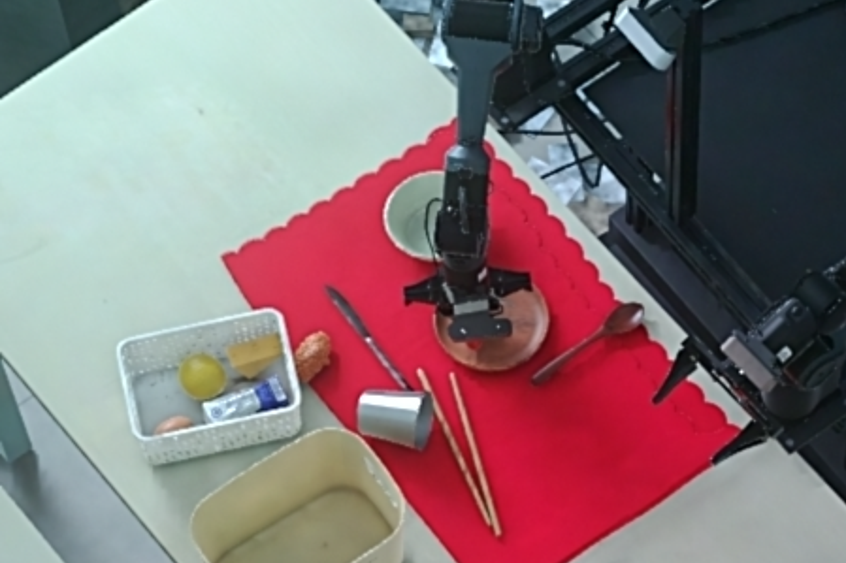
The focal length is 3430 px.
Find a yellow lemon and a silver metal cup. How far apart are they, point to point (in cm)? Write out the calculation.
Yellow lemon: at (200, 379), depth: about 436.3 cm
Silver metal cup: at (417, 417), depth: about 438.7 cm
Offset across the image: about 27.8 cm
Depth offset = 438.7 - 436.3 = 2.4 cm
Distance = sqrt(offset across the image^2 + depth offset^2) = sqrt(27.8^2 + 2.4^2) = 27.9 cm
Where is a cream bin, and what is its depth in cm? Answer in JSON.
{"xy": [311, 556], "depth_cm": 431.9}
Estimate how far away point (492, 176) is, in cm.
454.4
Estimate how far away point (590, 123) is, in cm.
460.1
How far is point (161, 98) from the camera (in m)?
4.599
